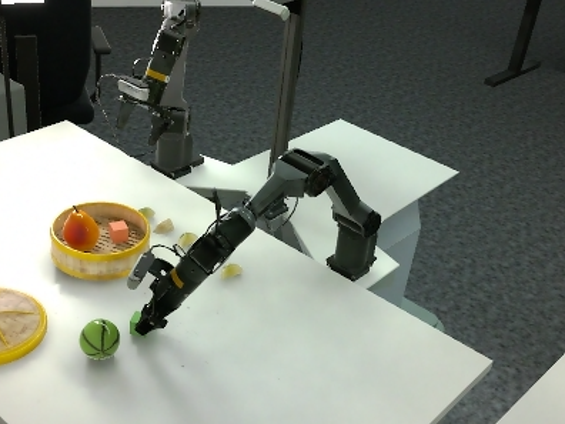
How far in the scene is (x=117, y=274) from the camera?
5.638 ft

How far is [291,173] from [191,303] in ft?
1.216

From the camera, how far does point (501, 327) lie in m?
2.970

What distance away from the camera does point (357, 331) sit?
1.669m

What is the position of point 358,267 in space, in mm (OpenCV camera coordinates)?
(173, 127, 1845)

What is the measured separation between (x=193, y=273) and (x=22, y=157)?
884 mm

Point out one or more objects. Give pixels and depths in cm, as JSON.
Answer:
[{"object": "green toy watermelon", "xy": [103, 344], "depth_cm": 146.4}, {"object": "orange pear", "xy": [82, 227], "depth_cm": 171.0}]

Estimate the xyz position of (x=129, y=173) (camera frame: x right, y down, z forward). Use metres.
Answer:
(-0.404, -0.102, 2.114)

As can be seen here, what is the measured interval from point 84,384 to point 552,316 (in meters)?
2.124

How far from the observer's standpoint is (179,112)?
209.5 centimetres

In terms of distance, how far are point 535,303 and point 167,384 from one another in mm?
2029

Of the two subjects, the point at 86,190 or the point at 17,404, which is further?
the point at 86,190

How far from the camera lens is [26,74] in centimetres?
278.9

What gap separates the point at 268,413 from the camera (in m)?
1.444

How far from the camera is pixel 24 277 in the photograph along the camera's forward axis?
1.690 metres

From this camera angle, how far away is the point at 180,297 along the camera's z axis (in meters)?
1.501

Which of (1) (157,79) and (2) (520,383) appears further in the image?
(2) (520,383)

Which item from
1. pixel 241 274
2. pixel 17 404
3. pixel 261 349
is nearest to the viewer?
pixel 17 404
